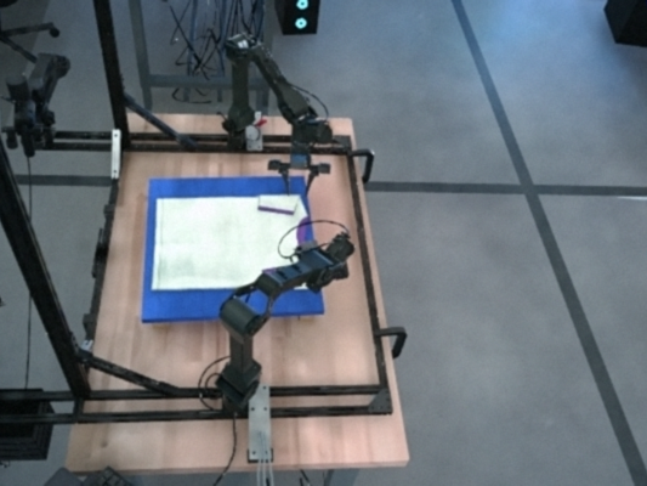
I need to know: is the spot at pixel (304, 423) nearer the camera than the spot at pixel (540, 373) is? -> Yes
I need to know: is the board located at (166, 308) nearer the camera than the spot at pixel (528, 187) is? -> Yes
I need to know: is the spot at pixel (484, 369) nearer the camera than the spot at pixel (412, 177) is? -> Yes
I need to know: is the spot at pixel (380, 148) nearer the camera than the spot at pixel (435, 328) is? -> No
need distance the board located at (166, 308) to the spot at pixel (435, 328)
Report lengths in centimetres. -> About 146 cm
